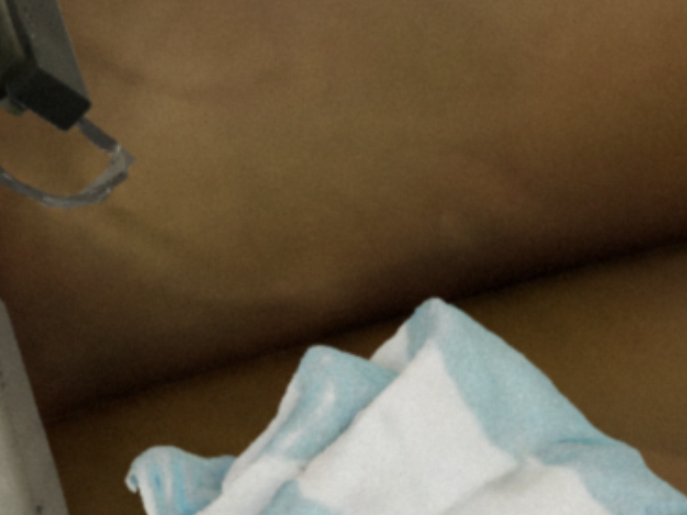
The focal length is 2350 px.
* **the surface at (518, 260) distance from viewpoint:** 1.54m
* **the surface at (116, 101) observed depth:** 1.36m
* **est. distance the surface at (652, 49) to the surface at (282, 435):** 0.36m
